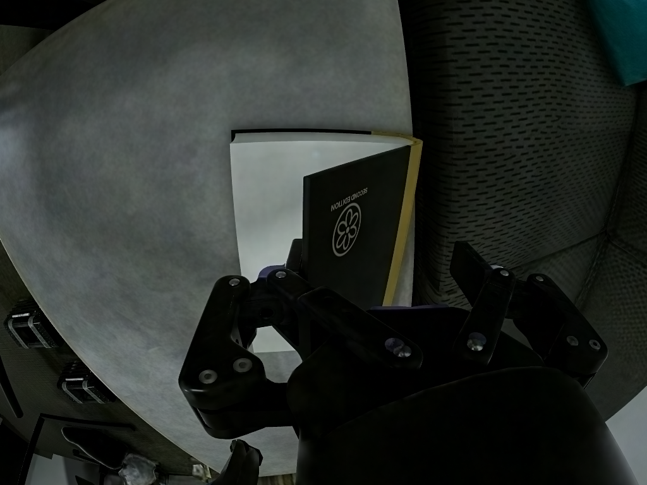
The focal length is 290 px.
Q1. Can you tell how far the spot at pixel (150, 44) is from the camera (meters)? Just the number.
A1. 0.177

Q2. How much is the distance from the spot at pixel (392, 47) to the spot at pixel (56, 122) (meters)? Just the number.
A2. 0.341

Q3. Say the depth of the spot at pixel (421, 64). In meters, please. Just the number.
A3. 0.314

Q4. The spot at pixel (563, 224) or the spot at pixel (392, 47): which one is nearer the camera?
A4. spot at pixel (392, 47)

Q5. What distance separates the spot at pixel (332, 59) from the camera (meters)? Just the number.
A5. 0.216

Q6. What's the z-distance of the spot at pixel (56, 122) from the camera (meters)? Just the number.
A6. 0.184

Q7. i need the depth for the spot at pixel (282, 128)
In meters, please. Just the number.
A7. 0.238

